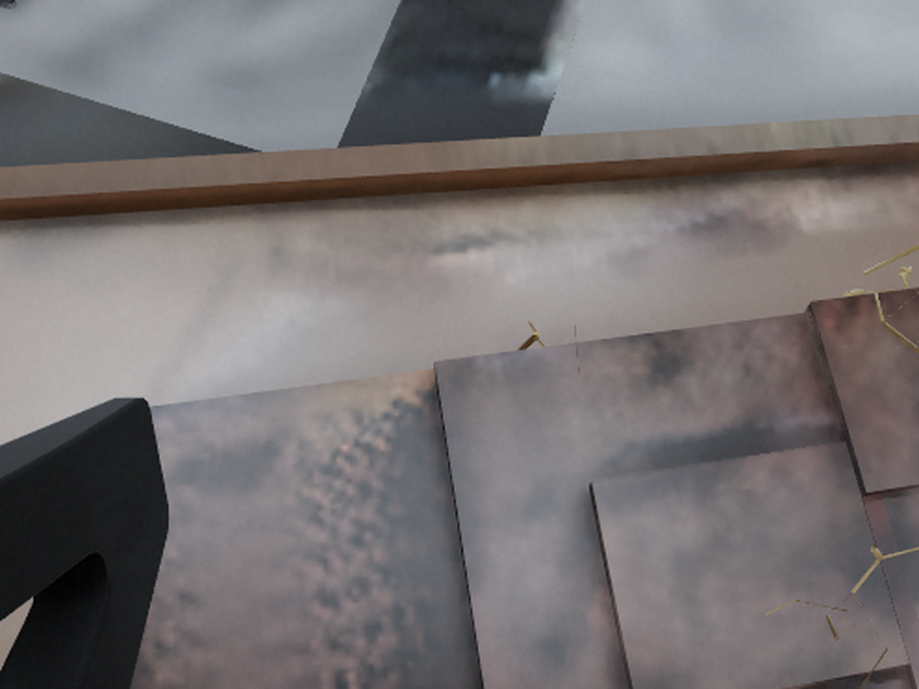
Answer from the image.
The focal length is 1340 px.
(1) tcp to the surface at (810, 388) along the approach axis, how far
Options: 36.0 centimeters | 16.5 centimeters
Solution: 16.5 centimeters
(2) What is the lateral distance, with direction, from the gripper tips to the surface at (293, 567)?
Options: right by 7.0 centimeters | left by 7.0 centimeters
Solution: left by 7.0 centimeters
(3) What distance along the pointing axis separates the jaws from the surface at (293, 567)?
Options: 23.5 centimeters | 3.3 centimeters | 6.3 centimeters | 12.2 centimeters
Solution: 12.2 centimeters
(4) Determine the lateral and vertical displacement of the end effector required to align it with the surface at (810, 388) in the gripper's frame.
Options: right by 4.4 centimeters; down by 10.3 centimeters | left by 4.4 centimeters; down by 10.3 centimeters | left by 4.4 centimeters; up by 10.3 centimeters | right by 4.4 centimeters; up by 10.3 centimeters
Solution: right by 4.4 centimeters; down by 10.3 centimeters
